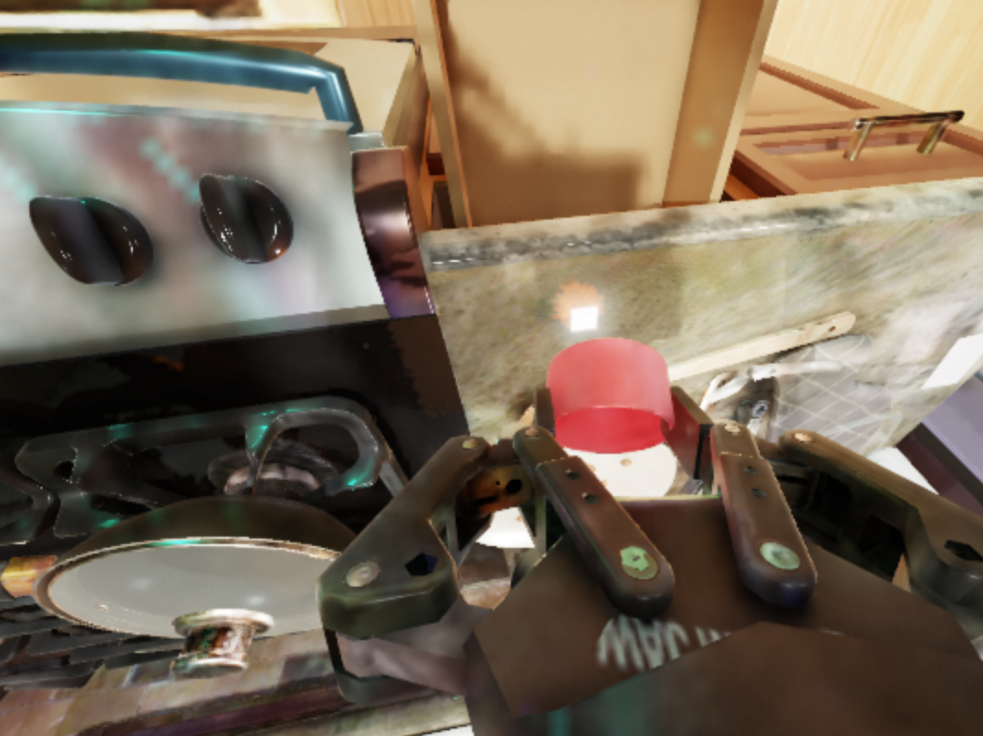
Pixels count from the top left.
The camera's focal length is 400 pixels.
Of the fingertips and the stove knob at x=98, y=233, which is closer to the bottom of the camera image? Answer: the fingertips
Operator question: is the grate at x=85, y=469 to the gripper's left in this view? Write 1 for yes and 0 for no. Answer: 1
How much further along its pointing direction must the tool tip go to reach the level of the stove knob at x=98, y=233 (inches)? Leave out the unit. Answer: 3.1
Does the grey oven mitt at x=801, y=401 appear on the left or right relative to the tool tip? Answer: right
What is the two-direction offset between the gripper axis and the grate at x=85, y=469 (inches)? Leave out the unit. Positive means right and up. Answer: -12.2, -2.8
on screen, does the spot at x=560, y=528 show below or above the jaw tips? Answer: below
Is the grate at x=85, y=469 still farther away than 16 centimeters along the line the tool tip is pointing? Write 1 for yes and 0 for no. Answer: 0
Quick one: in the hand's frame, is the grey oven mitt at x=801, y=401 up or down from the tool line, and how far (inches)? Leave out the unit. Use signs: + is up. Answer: -3.7
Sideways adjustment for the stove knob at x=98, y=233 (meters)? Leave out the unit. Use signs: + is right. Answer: -0.260
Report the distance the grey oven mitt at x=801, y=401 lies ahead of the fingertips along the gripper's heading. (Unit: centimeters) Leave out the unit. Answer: 20.9
